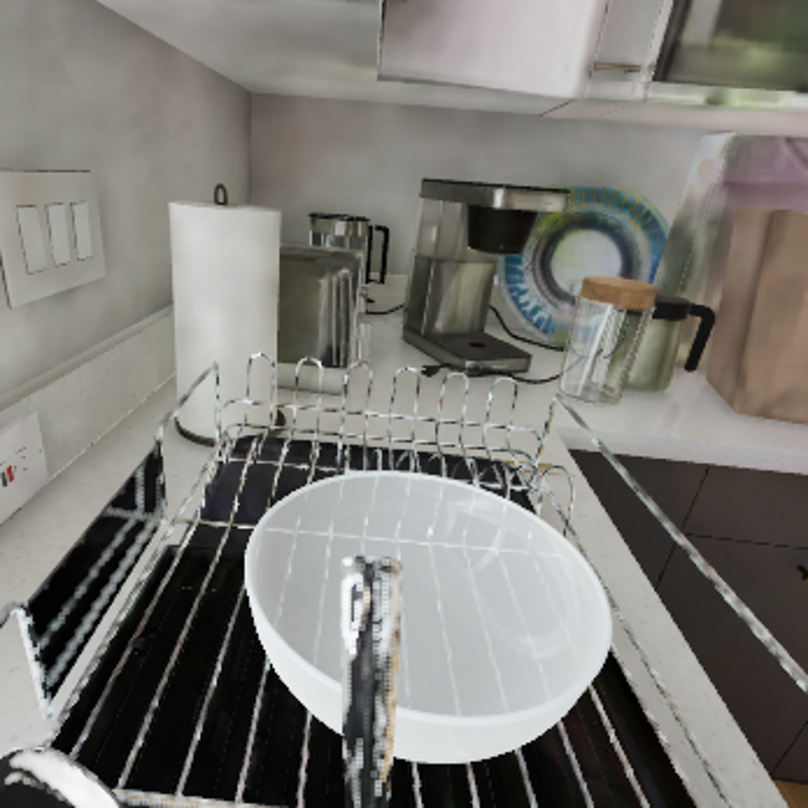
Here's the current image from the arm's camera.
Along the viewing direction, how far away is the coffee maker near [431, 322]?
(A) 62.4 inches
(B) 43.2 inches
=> (B)
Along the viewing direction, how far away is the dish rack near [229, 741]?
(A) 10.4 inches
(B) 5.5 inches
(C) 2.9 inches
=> (A)
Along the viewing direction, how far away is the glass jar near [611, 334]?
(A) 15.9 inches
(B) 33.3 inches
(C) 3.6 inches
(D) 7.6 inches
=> (B)
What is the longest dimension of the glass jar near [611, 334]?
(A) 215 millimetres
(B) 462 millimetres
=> (A)
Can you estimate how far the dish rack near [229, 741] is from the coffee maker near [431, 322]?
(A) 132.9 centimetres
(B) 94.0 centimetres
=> (B)
